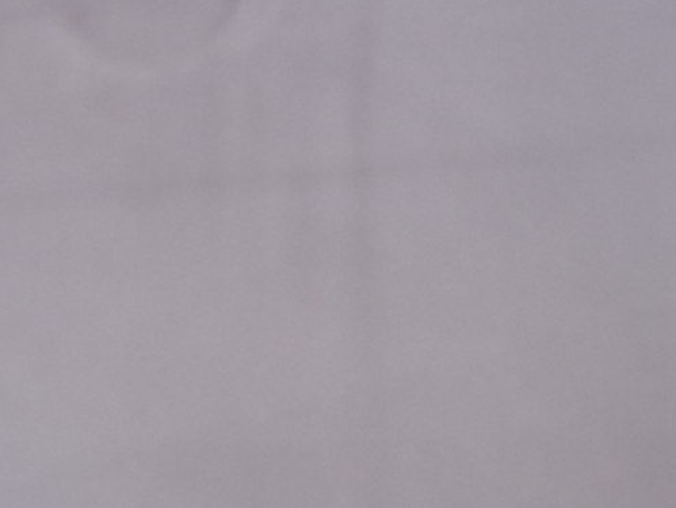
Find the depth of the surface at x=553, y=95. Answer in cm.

16.1 centimeters.

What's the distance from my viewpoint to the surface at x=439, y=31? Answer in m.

0.166 meters.

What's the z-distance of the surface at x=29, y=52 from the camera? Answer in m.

0.170 meters.

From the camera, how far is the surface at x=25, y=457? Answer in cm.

15.2 centimeters.

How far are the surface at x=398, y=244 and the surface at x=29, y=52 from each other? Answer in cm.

5.3 centimeters.

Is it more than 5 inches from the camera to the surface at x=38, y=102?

Yes.

